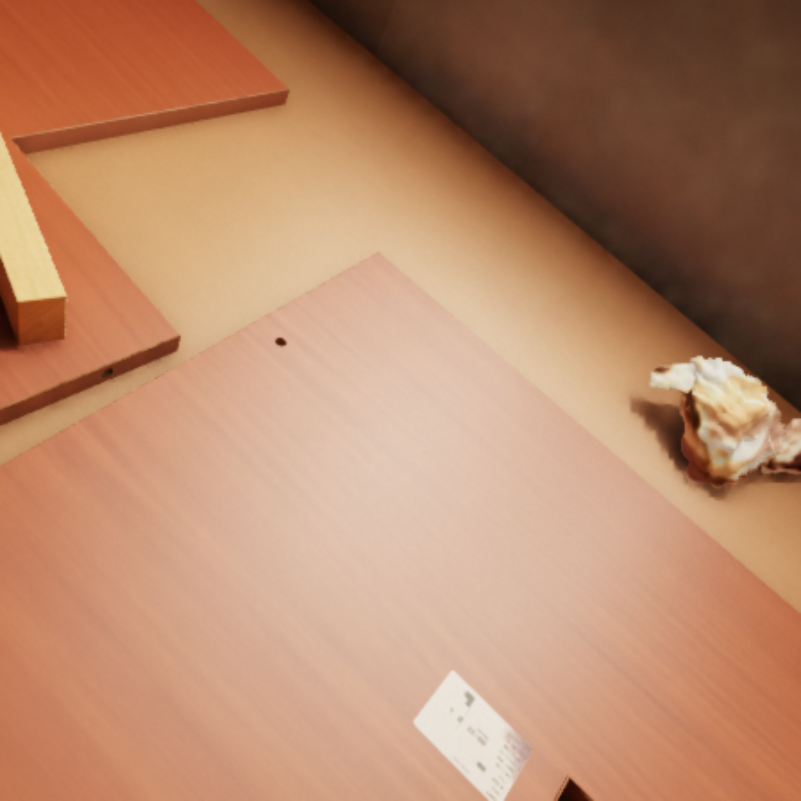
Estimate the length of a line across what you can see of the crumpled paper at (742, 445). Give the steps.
Real size ~ 8.5 cm
Edge pixels: (731, 483), (762, 386)
Size in pixels = sqrt((762 - 731)**2 + (483 - 386)**2) = 102 px
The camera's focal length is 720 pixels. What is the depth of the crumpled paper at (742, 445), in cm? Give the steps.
Distance from the camera = focal length * real size / size in pixels = 720 * 8.5 / 102 = 60.0 cm
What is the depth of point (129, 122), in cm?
59.7
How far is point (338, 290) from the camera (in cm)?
55.6
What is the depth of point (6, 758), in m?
0.31
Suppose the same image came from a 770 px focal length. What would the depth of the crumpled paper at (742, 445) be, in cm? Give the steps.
Distance from the camera = focal length * real size / size in pixels = 770 * 8.5 / 102 = 64.2 cm
